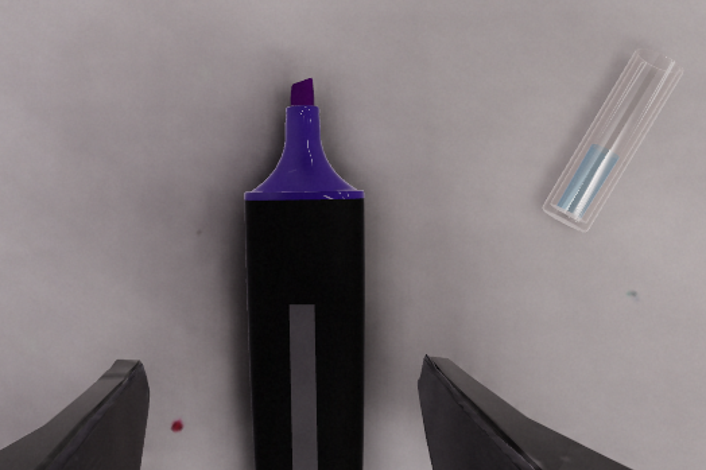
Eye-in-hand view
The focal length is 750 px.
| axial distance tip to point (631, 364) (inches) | 0.6 |
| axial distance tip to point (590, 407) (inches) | 0.3 |
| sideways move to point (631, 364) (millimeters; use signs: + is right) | +80 |
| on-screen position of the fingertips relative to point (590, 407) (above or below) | above |
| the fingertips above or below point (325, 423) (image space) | above |
